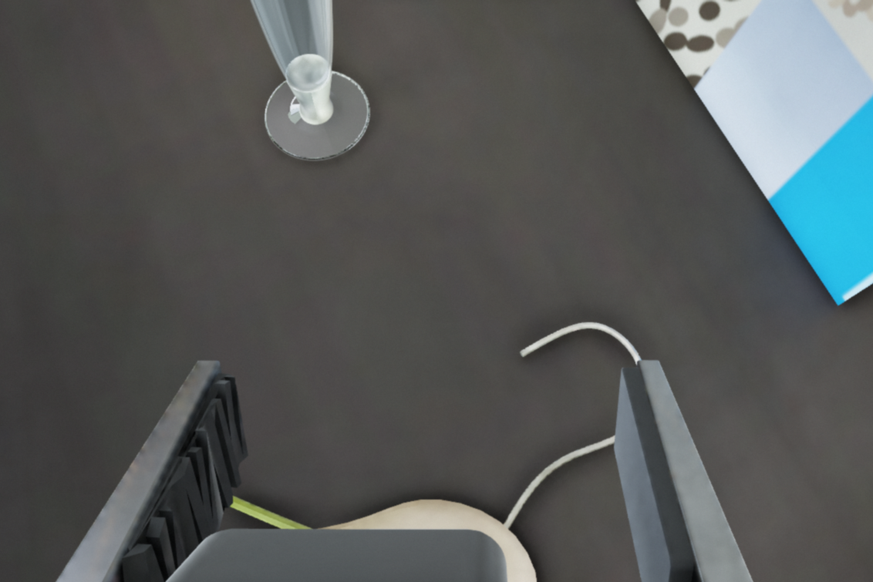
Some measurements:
The gripper is lined up with the clear tall footed glass at <302, 35> once it moves 5.7 cm to the left and 2.8 cm up.
The gripper is lined up with pixel <24, 441> once it moves 16.9 cm to the left and 11.3 cm down.
The remaining forward travel before the fingers are even with the clear tall footed glass at <302, 35> is 19.4 cm.
Depth-wise, along the approach, pixel <24, 441> lies in front of the fingers by 13.3 cm.
